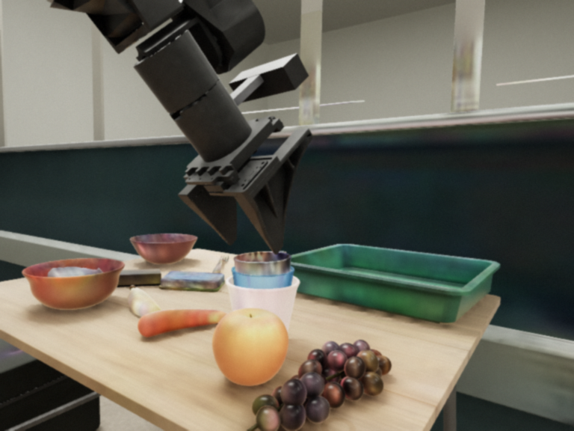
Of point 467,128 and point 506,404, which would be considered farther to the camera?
point 467,128

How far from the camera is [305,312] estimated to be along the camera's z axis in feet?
2.079

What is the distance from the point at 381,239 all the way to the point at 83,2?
0.838 meters

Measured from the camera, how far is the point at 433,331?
561 mm

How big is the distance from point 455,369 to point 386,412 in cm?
13.3

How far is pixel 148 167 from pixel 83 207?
0.467 meters

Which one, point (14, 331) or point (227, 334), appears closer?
point (227, 334)

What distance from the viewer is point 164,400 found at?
0.373 metres

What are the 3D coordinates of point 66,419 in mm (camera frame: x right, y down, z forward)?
(-532, 492, 966)

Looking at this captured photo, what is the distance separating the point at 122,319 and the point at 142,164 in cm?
102.4

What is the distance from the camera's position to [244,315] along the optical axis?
16.29 inches

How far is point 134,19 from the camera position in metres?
0.310

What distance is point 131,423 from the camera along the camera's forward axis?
1.080 meters

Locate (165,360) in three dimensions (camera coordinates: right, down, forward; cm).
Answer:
(-13.9, 16.5, 45.6)

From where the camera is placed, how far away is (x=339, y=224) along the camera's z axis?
1.072m

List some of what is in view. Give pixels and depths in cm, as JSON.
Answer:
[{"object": "blue grey sponge", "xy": [184, 283], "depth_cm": 74.3}, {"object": "red brown bowl", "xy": [51, 295], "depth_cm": 58.9}, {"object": "orange carrot", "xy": [154, 323], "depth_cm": 51.3}, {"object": "green plastic tray", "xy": [439, 289], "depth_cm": 57.0}, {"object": "orange yellow apple", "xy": [241, 337], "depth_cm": 38.0}, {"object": "grey cloth", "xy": [57, 273], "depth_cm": 58.4}]

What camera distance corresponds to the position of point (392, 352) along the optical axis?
48.9cm

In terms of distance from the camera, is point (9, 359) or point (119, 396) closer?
point (119, 396)
